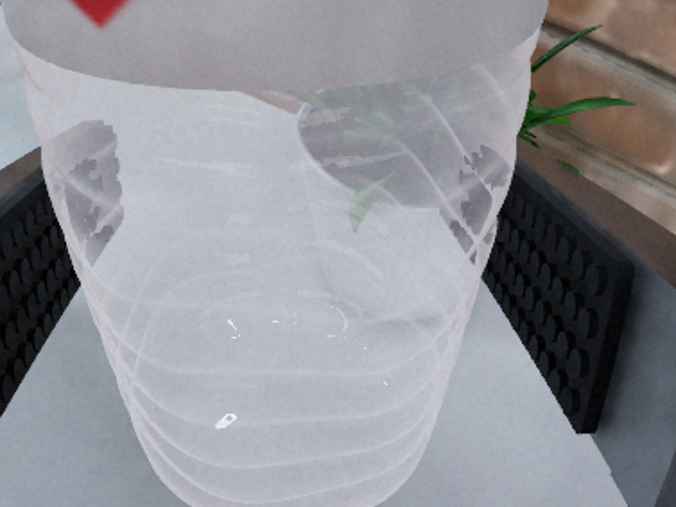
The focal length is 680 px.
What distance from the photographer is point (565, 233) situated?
0.240 ft

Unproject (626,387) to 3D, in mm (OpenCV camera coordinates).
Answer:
(29, 13, 61)

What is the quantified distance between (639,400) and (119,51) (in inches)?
2.21

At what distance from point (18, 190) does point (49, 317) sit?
0.057ft

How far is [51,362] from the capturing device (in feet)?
1.059

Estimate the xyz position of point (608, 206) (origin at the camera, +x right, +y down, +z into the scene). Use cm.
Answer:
(3.2, -0.6, 7.5)

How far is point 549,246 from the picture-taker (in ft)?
0.247

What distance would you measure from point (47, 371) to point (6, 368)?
0.275 metres

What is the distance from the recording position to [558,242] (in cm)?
7.4

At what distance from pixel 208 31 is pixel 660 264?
0.045 metres

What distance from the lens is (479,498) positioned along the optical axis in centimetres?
28.4

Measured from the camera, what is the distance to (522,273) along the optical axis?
88mm

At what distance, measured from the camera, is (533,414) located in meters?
0.318

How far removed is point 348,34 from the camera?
0.171ft

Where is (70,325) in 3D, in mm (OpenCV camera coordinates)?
(-143, 37, 341)

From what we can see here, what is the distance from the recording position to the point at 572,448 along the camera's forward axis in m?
0.305
